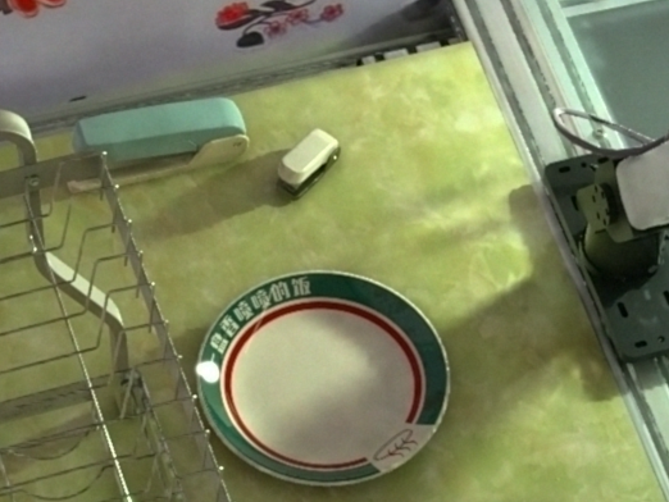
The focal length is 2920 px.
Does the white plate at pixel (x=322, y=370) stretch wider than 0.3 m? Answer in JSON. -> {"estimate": false}
